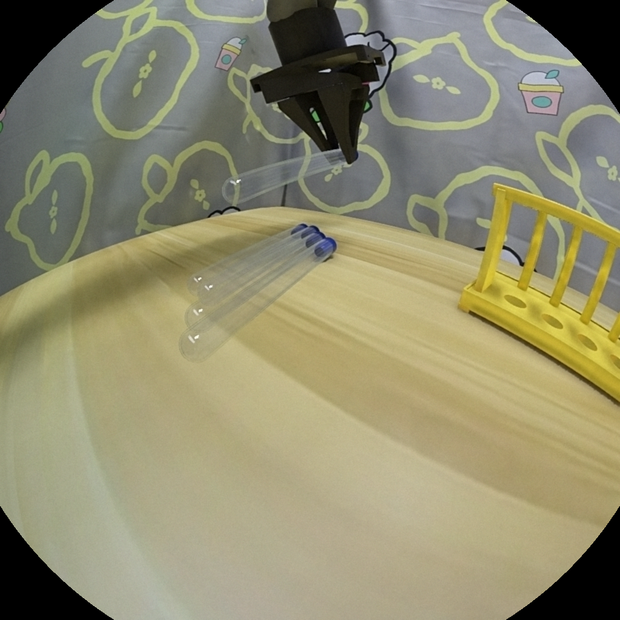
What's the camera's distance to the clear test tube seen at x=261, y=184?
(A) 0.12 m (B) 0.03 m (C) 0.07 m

(A) 0.12 m

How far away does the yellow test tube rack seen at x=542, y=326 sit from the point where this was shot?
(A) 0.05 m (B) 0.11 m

(B) 0.11 m

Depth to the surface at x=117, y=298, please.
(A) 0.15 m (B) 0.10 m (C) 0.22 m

(A) 0.15 m

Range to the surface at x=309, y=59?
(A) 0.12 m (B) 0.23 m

(A) 0.12 m

